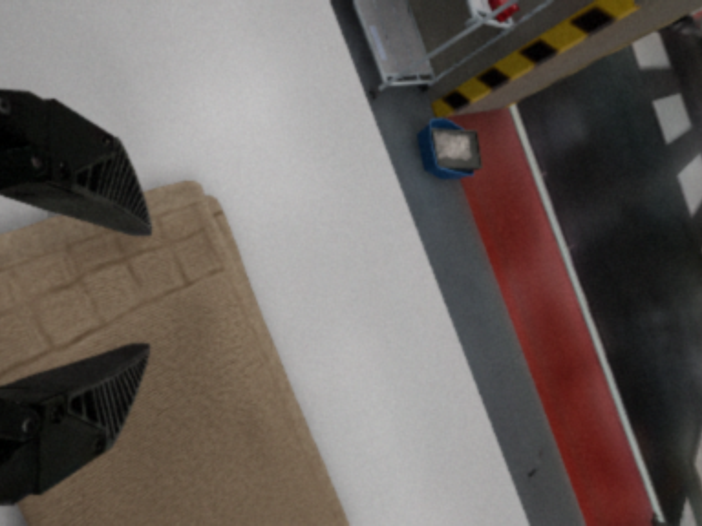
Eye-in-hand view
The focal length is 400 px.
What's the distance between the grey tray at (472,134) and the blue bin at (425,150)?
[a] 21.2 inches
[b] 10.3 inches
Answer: [b]
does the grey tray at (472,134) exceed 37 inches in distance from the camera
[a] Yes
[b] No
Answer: [a]
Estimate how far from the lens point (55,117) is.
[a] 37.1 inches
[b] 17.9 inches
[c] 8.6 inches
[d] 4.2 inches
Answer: [d]
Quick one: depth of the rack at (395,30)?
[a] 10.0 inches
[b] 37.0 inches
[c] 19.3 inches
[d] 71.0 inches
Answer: [d]
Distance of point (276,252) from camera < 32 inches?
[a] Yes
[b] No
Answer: [a]
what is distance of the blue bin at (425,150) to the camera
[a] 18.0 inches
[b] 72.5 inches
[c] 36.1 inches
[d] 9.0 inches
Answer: [b]
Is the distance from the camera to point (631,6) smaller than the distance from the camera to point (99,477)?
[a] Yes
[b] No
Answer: [b]
